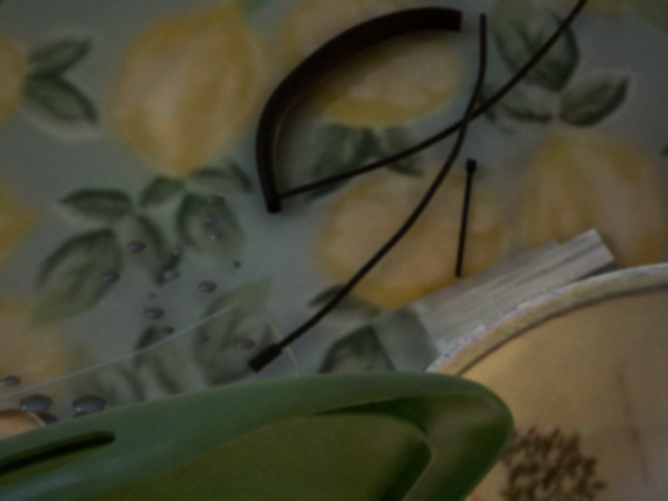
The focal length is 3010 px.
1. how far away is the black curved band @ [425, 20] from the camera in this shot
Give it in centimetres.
137
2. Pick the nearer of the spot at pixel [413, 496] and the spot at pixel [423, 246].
spot at pixel [413, 496]
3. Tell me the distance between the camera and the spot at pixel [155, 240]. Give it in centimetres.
133
